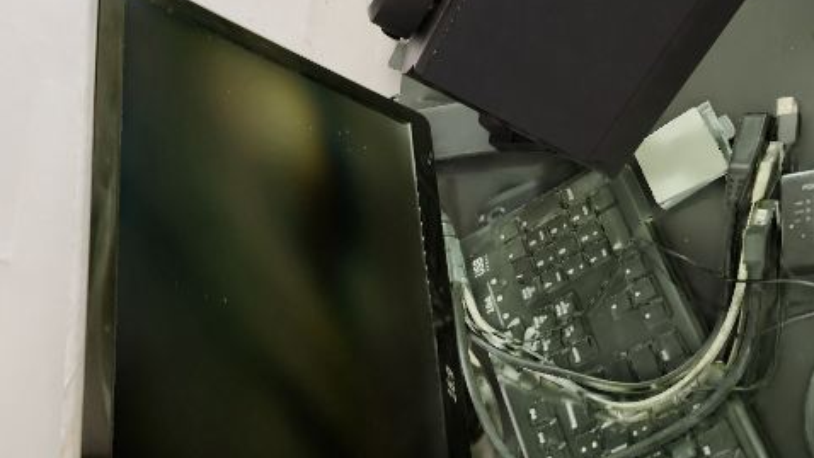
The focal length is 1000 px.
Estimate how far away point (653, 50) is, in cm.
30.7
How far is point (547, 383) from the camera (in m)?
0.715
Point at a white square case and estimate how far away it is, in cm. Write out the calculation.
Pixel: (690, 157)
Edges: (647, 178), (733, 125)
Span in pixels = sqrt((733 - 647)^2 + (178 - 125)^2) = 101 px
Real span: about 7.1 cm
Distance = focal length * real span / span in pixels = 1000 * 7.1 / 101 = 70.3 cm
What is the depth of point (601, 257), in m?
0.724
